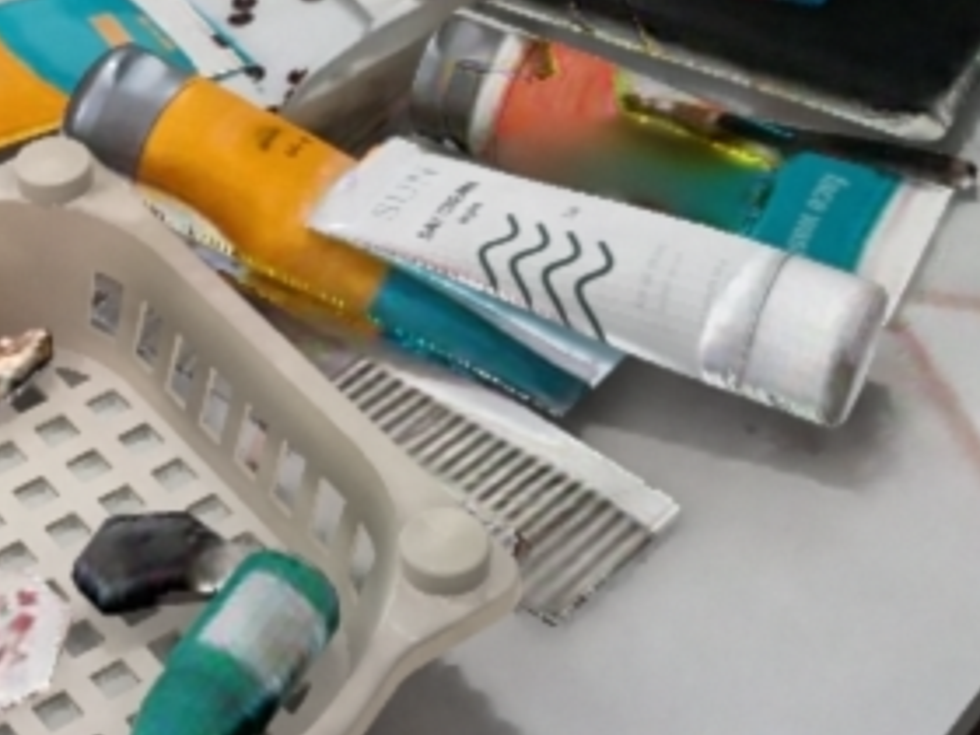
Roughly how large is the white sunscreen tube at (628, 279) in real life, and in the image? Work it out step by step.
Actual span ≈ 12.7 cm
Opposite edges: (357, 189), (871, 360)
Span in pixels = √((871 − 357)² + (360 − 189)²) = 542 px
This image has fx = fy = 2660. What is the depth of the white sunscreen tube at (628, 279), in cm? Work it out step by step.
Distance = focal length × actual span / span in pixels = 2660 × 12.7 / 542 = 62.3 cm
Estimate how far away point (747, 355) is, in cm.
58.9
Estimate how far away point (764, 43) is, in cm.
68.7
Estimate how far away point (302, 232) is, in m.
0.63
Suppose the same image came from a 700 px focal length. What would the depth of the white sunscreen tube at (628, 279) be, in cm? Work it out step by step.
Distance = focal length × actual span / span in pixels = 700 × 12.7 / 542 = 16.4 cm
